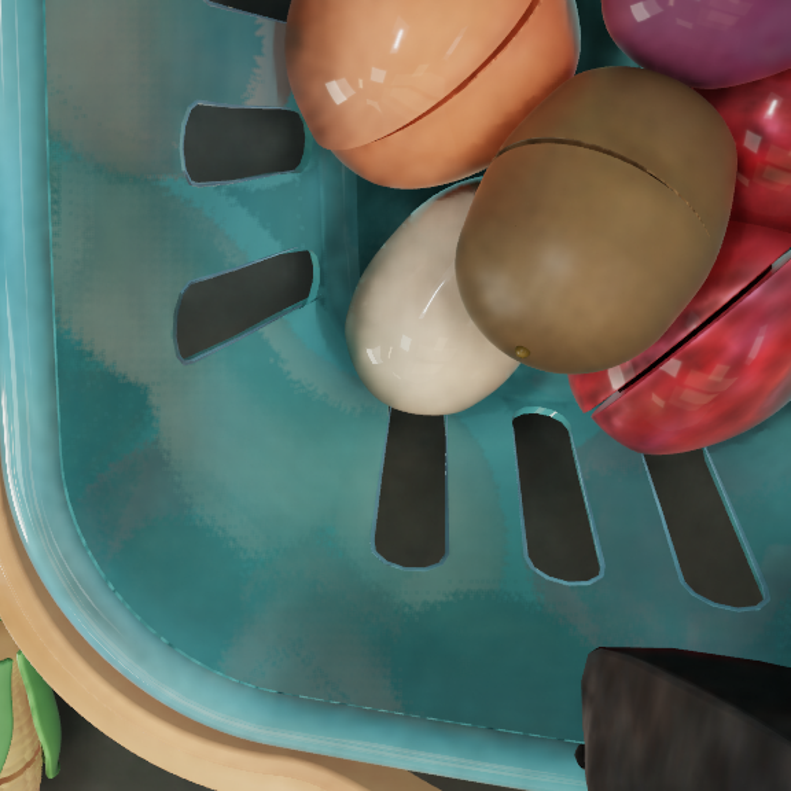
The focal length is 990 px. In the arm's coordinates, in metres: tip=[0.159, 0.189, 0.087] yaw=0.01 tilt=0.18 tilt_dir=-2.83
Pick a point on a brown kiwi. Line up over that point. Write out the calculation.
Brown kiwi: pixel (606, 245)
Going straight down, the gripper lands at: (361, 329)
Gap right in the picture: about 0.044 m
Gap up in the picture: about 0.026 m
Picture right, in the arm's axes = (cos(yaw), sin(yaw)) = (cos(0.01), sin(0.01)) = (1.000, 0.010)
Picture up, in the arm's axes = (-sin(yaw), cos(yaw)) = (-0.010, 1.000)
Move = gap right * picture right + gap up * picture up = 0.044 * (1.000, 0.010) + 0.026 * (-0.010, 1.000) = (0.044, 0.026) m
New position = tip + move = (0.159, 0.189) + (0.044, 0.026) = (0.203, 0.215) m
Distance to move = sqrt(0.044^2 + 0.026^2) = 0.051 m
Lined up before moving (within 0.02 m)? 0.051 >= 0.02, so no
